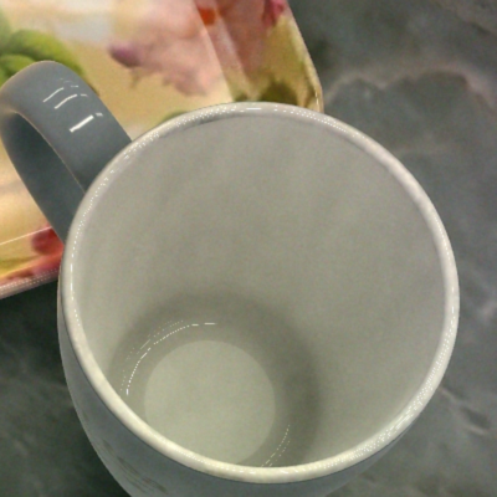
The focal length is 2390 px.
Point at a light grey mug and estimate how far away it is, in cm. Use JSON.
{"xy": [261, 343], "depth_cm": 49.1}
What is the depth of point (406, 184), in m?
0.419
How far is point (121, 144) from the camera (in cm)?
43.8
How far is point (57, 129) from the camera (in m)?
0.435
